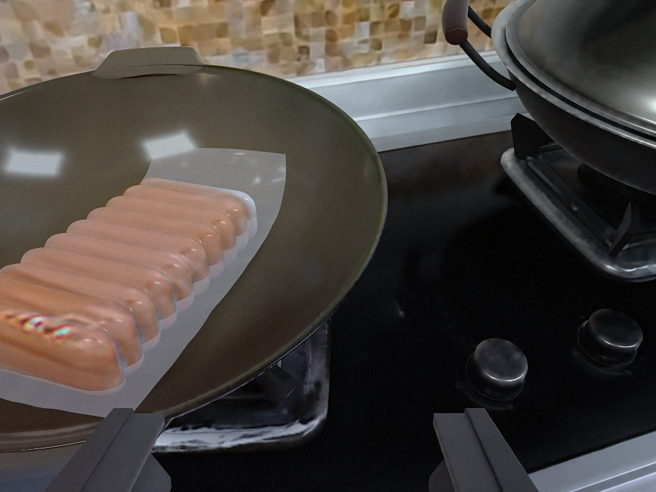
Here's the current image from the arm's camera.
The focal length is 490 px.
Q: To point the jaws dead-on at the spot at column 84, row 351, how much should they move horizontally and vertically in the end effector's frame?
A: To line the gripper up with the spot at column 84, row 351 in its own frame, it should move 11.7 centimetres to the left and 4.1 centimetres down.
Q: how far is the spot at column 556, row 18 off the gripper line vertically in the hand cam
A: In gripper coordinates, the vertical delta from the gripper's pointing axis to the spot at column 556, row 18 is 15.3 centimetres up.
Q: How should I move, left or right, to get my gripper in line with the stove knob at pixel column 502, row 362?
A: The lateral correction needed for the stove knob at pixel column 502, row 362 is to the right.
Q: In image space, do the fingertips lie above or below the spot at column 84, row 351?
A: In the 2D image, the fingertips are below the spot at column 84, row 351.
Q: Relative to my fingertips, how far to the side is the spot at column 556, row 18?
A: The left/right displacement of the spot at column 556, row 18 relative to the tool tip is 20.7 centimetres to the right.
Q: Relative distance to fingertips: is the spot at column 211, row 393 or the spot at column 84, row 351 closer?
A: Of the spot at column 84, row 351 and the spot at column 211, row 393, the fingertips are closer to the spot at column 211, row 393.
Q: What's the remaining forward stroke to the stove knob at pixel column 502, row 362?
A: Along the tool axis, the stove knob at pixel column 502, row 362 sits beyond the tool tip by 23.8 centimetres.
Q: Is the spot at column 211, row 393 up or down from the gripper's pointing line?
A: In the gripper's own frame, the vertical direction toward the spot at column 211, row 393 is down.
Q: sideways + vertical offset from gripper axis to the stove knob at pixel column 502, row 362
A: Aligning the claw with the stove knob at pixel column 502, row 362 in gripper coordinates takes 14.4 centimetres to the right and 11.5 centimetres down.
